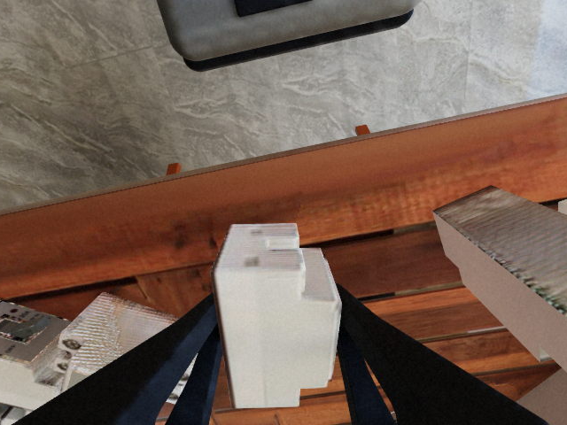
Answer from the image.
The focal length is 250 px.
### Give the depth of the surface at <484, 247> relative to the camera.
4.2 in

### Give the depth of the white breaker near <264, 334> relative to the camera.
3.8 in

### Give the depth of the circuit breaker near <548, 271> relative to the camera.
3.4 in

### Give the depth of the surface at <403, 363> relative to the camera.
2.2 in

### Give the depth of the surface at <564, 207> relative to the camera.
5.5 in

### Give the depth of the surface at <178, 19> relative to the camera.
16.6 in

